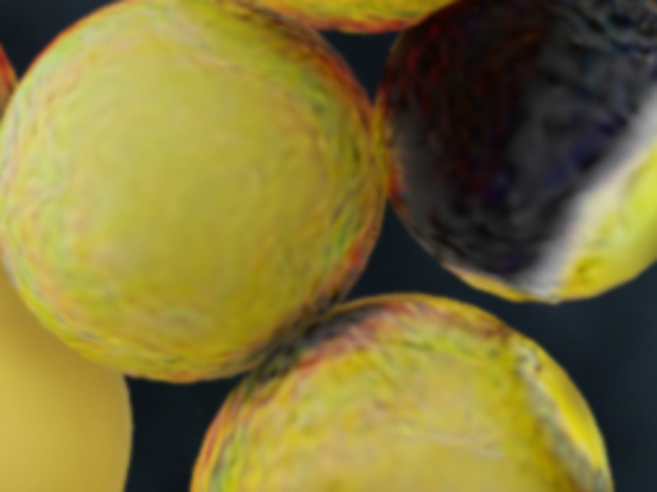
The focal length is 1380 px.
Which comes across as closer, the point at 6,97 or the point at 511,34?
the point at 511,34

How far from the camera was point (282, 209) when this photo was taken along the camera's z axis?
0.11m

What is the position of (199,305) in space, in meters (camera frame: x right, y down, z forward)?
(-0.010, 0.004, 0.109)

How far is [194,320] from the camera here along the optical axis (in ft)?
0.36

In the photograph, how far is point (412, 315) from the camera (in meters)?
0.11

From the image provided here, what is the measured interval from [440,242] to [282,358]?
1.5 centimetres

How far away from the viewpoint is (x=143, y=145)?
105mm

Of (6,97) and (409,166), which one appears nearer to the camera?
(409,166)

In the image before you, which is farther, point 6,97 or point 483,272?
point 6,97

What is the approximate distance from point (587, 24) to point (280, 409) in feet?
0.12

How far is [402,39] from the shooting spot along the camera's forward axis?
111 mm

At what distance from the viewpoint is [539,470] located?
103 millimetres

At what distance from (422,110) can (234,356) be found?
0.085 ft

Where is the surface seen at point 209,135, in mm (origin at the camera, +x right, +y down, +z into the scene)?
(-9, -8, 106)

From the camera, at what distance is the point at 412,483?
0.330ft

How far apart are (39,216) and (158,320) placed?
0.01 m

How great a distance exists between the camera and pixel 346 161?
0.11 metres
